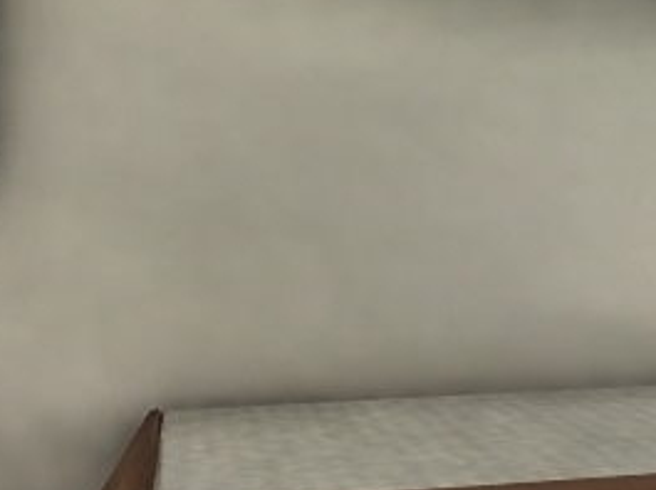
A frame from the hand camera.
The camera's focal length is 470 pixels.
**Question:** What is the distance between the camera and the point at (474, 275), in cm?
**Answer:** 12 cm.

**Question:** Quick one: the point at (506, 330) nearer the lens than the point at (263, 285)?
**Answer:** No.

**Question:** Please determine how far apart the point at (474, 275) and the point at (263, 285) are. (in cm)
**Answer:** 5 cm.

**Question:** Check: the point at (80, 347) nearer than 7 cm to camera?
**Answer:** No.

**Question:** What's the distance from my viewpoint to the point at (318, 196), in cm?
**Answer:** 11 cm.

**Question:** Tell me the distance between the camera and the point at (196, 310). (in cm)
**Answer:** 10 cm.

